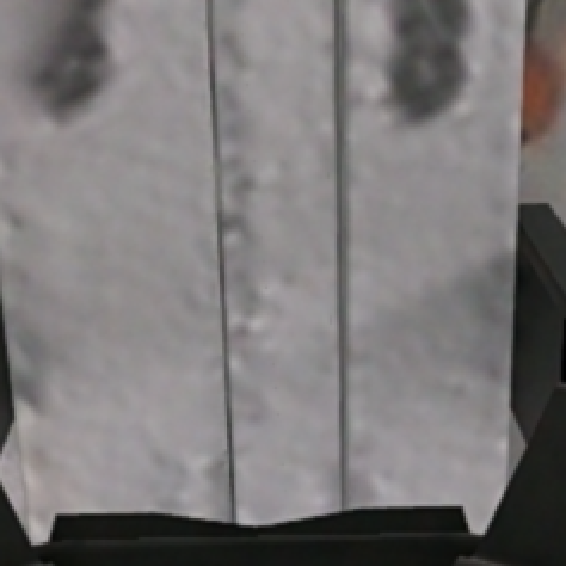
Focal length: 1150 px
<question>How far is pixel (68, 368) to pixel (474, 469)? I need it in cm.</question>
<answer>5.2 centimeters</answer>
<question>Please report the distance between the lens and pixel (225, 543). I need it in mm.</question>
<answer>84 millimeters</answer>
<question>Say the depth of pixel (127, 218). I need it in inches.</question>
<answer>5.2 inches</answer>
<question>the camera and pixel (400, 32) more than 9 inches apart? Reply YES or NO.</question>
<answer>NO</answer>
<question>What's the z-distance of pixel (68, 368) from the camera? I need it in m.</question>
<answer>0.140 meters</answer>
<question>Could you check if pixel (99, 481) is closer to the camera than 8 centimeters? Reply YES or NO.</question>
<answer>NO</answer>
